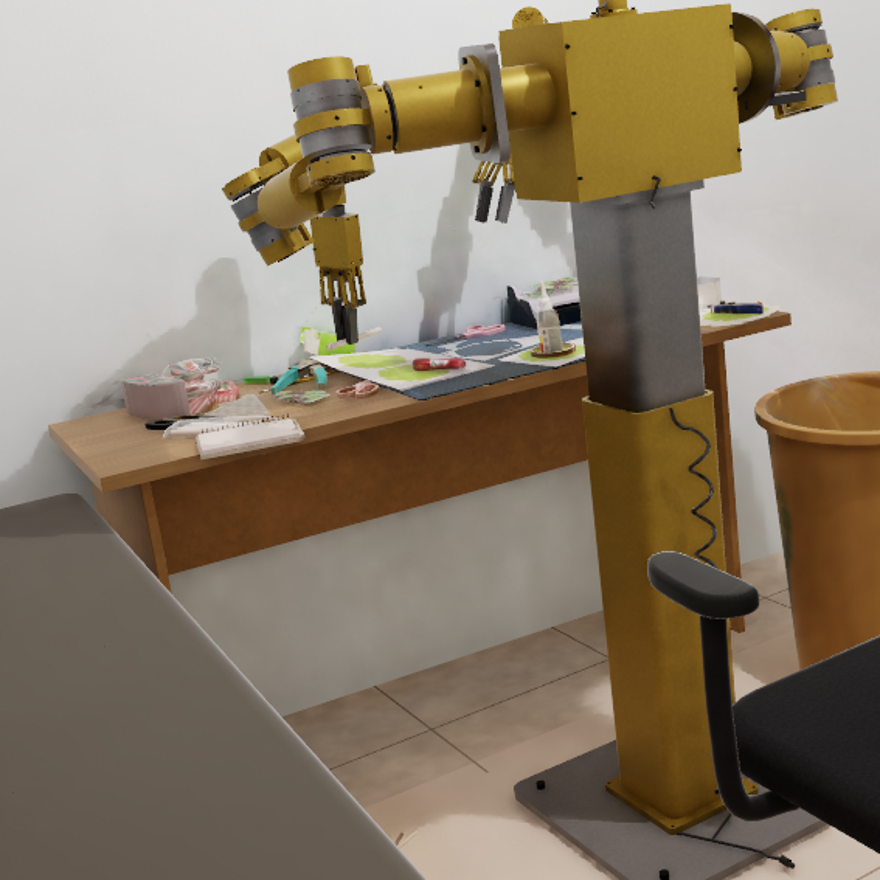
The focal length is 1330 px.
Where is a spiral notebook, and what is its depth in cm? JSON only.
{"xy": [219, 438], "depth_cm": 218.3}
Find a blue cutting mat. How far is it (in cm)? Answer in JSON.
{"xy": [472, 382], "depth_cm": 240.1}
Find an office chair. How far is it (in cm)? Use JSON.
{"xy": [862, 711], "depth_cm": 162.3}
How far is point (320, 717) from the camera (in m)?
2.804
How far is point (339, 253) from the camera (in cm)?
239.0
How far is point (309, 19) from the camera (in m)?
2.579
